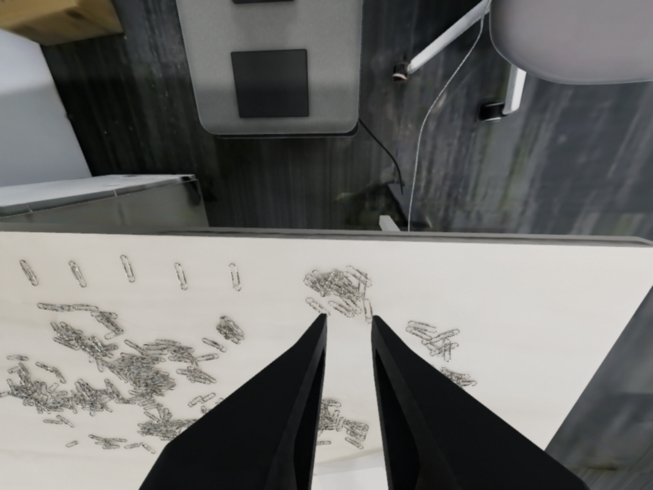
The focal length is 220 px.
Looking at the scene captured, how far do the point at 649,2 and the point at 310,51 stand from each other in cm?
56.5

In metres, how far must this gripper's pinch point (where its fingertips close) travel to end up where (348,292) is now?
0.088

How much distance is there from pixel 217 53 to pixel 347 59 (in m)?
0.341

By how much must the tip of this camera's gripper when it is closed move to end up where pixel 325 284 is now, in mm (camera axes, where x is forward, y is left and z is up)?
(84, 12, 4)

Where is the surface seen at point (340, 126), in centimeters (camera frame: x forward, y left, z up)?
(63.5, -3.9, 34.0)

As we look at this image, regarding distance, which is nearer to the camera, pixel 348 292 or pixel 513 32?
pixel 348 292

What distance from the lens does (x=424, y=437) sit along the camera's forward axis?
4.4 cm

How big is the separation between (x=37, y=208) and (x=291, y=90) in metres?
0.597

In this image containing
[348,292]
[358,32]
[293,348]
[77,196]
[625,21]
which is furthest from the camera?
[358,32]

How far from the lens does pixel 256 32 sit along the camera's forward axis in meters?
0.560

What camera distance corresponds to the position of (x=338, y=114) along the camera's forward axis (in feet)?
2.021

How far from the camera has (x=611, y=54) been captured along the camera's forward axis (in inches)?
12.52

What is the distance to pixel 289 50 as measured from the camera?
0.564 metres

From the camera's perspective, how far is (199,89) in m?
0.616

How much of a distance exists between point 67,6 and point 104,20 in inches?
3.30

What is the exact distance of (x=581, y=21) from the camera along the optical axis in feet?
0.980

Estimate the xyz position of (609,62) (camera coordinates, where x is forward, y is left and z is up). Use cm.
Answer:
(32.5, -41.3, 26.6)

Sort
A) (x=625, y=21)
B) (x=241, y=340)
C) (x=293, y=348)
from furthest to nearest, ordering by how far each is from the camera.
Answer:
(x=625, y=21)
(x=241, y=340)
(x=293, y=348)

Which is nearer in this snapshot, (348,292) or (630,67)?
(348,292)

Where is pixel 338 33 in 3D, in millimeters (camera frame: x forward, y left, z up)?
(549, -31, 522)

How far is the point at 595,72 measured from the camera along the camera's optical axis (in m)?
0.336

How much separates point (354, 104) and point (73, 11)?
832mm

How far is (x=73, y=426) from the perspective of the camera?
314 millimetres

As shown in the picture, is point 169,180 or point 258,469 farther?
point 169,180

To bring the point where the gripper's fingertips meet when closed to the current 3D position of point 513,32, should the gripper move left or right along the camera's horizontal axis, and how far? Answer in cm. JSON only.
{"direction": "right", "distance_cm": 25.7}

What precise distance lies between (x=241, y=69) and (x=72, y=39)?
0.684 metres

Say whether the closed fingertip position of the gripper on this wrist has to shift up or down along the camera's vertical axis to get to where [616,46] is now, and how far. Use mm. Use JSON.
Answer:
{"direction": "up", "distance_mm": 317}
